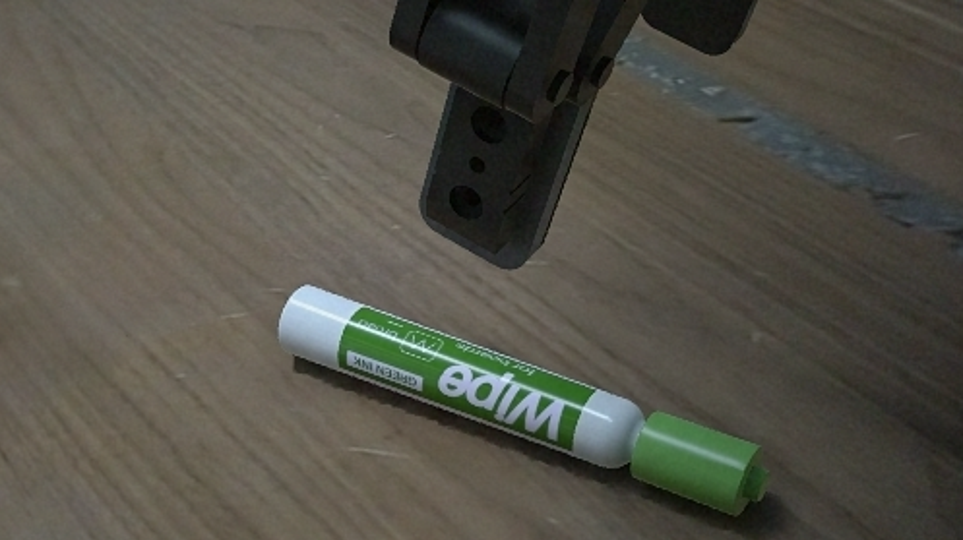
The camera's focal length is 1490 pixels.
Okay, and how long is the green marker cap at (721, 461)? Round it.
0.03m.

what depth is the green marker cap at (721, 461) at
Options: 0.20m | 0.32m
0.32m

